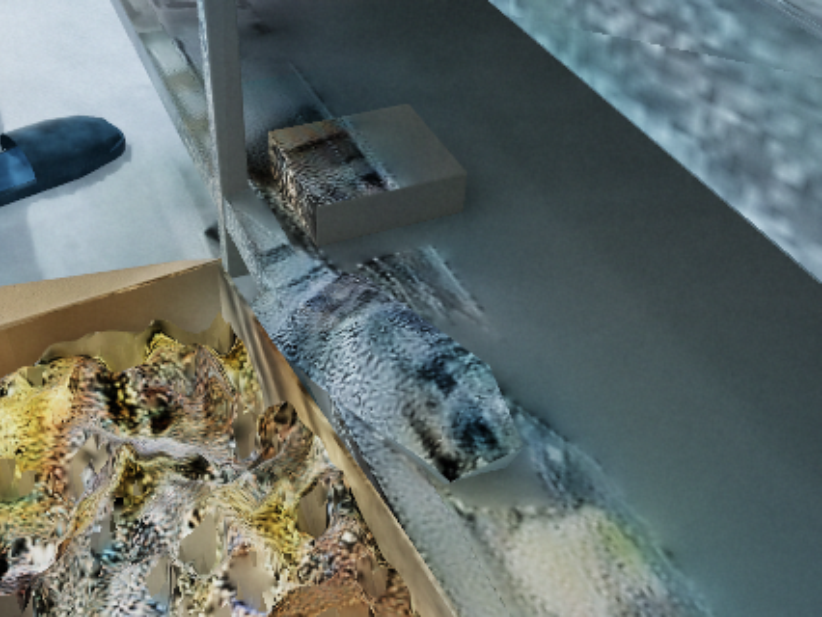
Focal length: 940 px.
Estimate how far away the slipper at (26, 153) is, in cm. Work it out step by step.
True span ≈ 9.1 cm
Edge pixels: (17, 127), (40, 192)
Span in the image = √((40 - 17)² + (192 - 127)²) = 69 px
Depth = focal length · true span / span in the image = 940 · 9.1 / 69 = 124.0 cm
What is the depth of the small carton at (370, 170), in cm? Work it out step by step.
True span ≈ 17.2 cm
Edge pixels: (283, 191), (450, 152)
Span in the image = √((450 - 283)² + (191 - 152)²) = 171 px
Depth = focal length · true span / span in the image = 940 · 17.2 / 171 = 94.5 cm
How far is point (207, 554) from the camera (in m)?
0.650
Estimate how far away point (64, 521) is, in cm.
70.8
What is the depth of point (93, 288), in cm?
84.1
